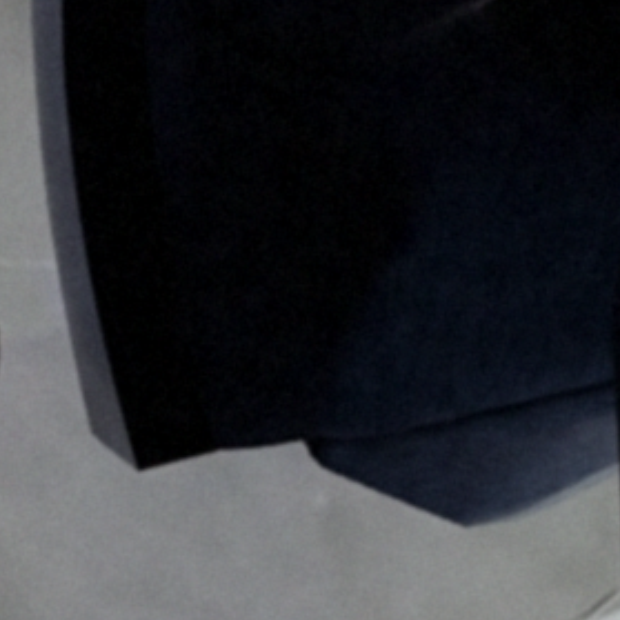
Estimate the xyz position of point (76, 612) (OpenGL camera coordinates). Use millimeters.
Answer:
(-438, -544, -1215)

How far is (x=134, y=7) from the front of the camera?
1.7 centimetres

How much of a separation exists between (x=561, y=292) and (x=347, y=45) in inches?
2.16

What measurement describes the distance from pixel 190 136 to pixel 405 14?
3.1 cm

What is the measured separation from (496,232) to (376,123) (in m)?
0.028

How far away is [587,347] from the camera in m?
0.113

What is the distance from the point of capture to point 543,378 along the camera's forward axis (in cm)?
11.2

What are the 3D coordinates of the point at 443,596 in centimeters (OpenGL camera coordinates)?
(20.2, -45.9, -108.9)

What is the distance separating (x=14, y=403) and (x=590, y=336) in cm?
104.8

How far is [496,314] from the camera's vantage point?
0.110 metres

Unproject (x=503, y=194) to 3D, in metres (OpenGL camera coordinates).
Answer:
(0.029, 0.018, -0.107)

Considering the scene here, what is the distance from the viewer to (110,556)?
1137mm

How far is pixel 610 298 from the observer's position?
11.4 centimetres

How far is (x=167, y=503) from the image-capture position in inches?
42.09

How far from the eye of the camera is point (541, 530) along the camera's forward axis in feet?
3.320

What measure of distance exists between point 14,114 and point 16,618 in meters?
0.943

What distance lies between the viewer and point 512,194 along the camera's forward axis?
0.354ft
